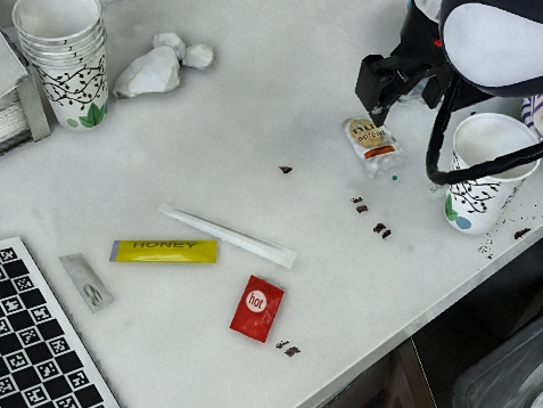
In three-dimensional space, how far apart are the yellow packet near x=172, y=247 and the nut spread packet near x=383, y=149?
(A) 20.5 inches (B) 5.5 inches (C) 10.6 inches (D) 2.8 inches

C

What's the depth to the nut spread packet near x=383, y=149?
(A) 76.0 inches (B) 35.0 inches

B

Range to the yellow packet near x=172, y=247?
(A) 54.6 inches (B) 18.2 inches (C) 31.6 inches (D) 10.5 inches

C

